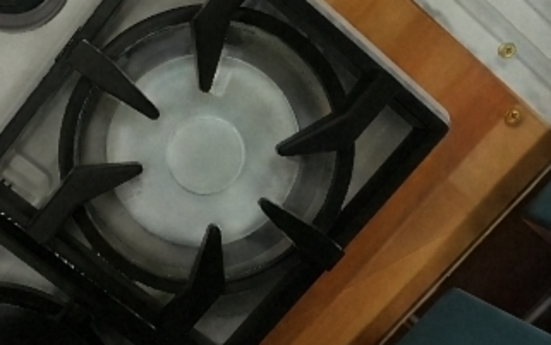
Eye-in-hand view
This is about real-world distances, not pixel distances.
| point <380, 249> / point <169, 222> distance | 102mm |
| sensor-to-point <169, 222> distance | 221mm |
| point <163, 122> z distance from camera | 212mm |
| foreground pick, point <380, 249> vs point <211, 9> | point <211, 9> |
| distance from camera to point <500, 158> | 277mm |
| depth reading for point <529, 191> | 278mm |
| lens-to-point <464, 96> distance | 267mm |
